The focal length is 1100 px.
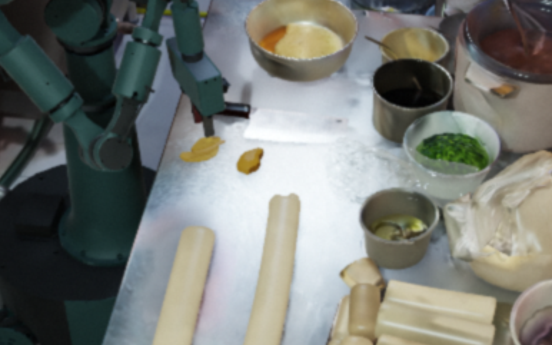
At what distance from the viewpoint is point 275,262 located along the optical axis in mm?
1767

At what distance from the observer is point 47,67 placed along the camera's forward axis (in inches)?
70.49

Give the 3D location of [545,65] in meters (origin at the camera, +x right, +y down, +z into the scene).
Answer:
(0.493, -0.196, 1.989)

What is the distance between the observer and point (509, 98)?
6.219 feet

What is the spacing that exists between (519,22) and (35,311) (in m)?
1.253

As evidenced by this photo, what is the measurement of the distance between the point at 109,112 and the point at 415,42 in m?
0.651

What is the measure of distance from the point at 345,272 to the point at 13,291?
1.039 m

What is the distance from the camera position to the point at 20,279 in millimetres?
2515

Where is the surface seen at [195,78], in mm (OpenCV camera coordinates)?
(-135, -158, 1846)

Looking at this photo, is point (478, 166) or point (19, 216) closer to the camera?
point (478, 166)

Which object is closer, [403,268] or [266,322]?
[266,322]

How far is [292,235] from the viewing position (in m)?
1.818

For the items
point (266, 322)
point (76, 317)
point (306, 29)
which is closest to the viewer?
point (266, 322)

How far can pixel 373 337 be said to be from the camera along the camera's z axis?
1602mm

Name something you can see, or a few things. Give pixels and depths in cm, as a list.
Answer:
- short cream dough roll (190, 266): 176.3 cm
- filled metal bowl (315, 50): 215.4 cm

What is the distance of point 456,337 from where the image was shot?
152.8cm

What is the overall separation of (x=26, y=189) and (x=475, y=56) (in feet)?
4.213

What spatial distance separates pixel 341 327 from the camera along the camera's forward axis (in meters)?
1.621
